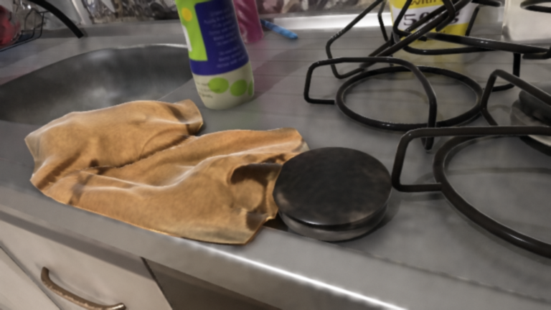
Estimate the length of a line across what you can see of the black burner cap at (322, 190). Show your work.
True size ≈ 7.2 cm
Endpoints: (276, 180), (387, 206)
Apparent size = √((387 − 276)² + (206 − 180)²) = 114 px
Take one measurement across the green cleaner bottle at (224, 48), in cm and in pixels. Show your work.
True size ≈ 6.1 cm
Endpoints: (189, 57), (244, 44)
Apparent size = √((244 − 189)² + (57 − 44)²) = 57 px
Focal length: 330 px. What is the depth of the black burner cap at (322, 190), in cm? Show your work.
Depth = focal length × true size ÷ apparent size = 330 × 7.2 ÷ 114 = 20.8 cm
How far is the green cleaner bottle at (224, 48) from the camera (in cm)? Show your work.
Depth = focal length × true size ÷ apparent size = 330 × 6.1 ÷ 57 = 35.3 cm
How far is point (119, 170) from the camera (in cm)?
28.2
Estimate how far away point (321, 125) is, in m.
0.313
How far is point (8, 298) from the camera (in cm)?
83.1
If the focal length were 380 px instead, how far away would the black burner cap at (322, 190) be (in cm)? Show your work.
Depth = focal length × true size ÷ apparent size = 380 × 7.2 ÷ 114 = 24.0 cm
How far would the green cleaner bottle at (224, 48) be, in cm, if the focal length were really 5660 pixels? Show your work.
Depth = focal length × true size ÷ apparent size = 5660 × 6.1 ÷ 57 = 605.7 cm
